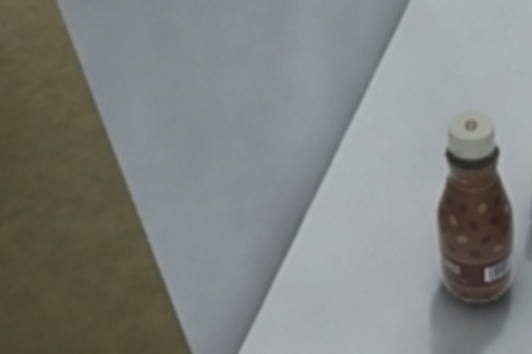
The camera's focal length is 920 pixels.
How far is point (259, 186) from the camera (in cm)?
71.5
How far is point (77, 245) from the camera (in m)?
1.909
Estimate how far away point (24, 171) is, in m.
2.117
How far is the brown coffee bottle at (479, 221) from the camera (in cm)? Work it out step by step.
Real size ≈ 5.6 cm
Endpoints: (436, 221), (513, 221)
Size in the image = 513 - 436 = 77 px
Distance = focal length * real size / size in the image = 920 * 5.6 / 77 = 66.9 cm
